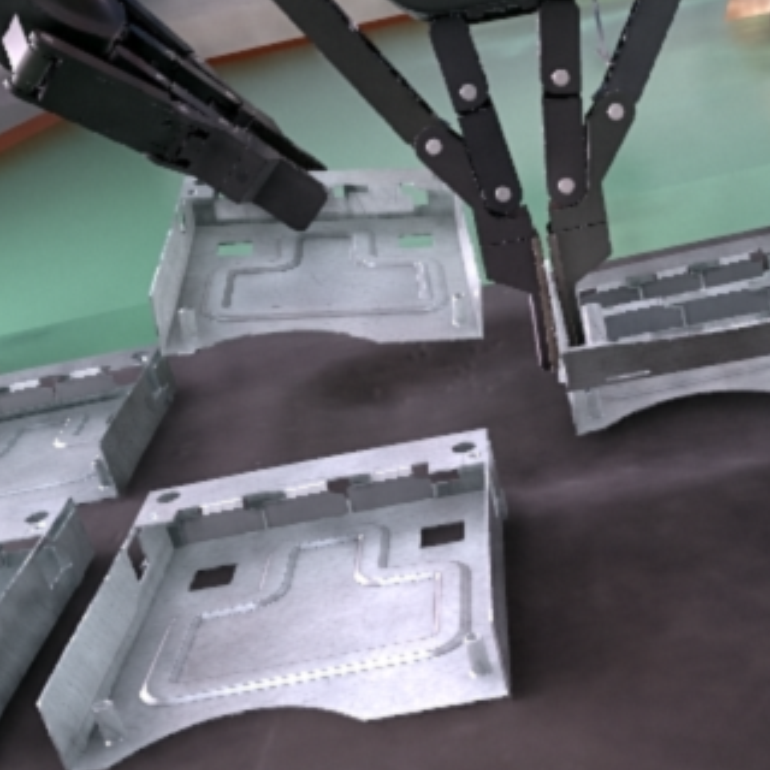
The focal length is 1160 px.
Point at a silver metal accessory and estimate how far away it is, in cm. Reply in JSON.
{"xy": [323, 265], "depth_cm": 46.7}
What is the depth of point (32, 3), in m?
0.40
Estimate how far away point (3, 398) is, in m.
0.51
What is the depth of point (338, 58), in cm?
28.7
